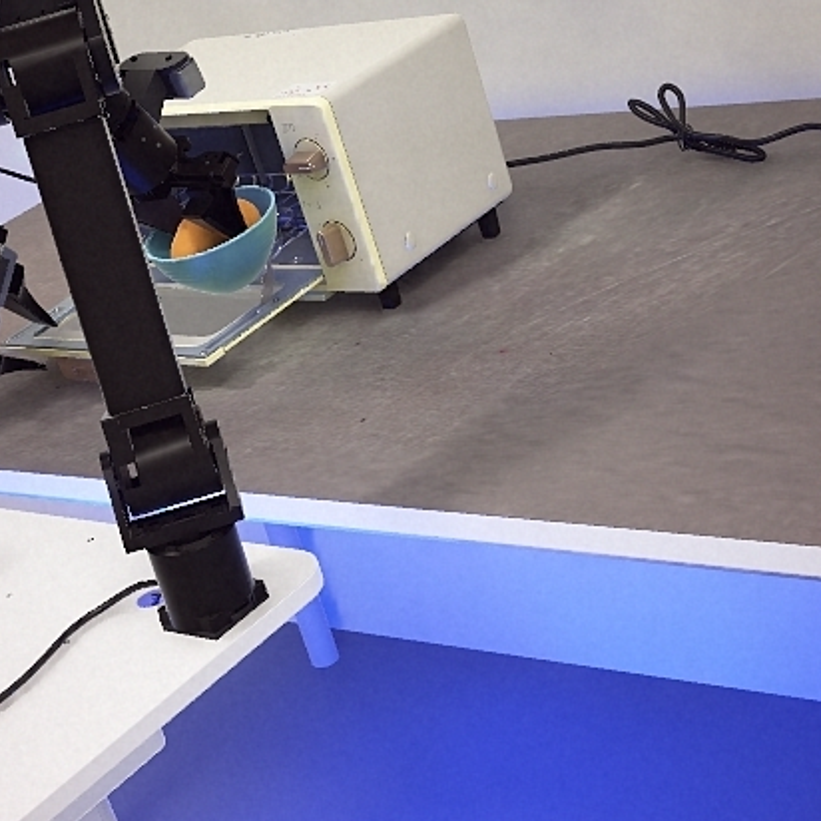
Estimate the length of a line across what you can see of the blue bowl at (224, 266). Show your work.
Real size ≈ 10.4 cm
Edges: (165, 276), (276, 218)
Apparent size = √((276 - 165)² + (276 - 218)²) = 125 px
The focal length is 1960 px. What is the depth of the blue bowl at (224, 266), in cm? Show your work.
Distance from the camera = focal length · real size / apparent size = 1960 · 10.4 / 125 = 163.1 cm
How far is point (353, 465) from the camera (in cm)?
145.4
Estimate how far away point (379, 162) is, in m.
1.673
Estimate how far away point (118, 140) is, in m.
1.537
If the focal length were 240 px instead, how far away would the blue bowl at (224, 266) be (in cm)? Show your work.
Distance from the camera = focal length · real size / apparent size = 240 · 10.4 / 125 = 20.0 cm
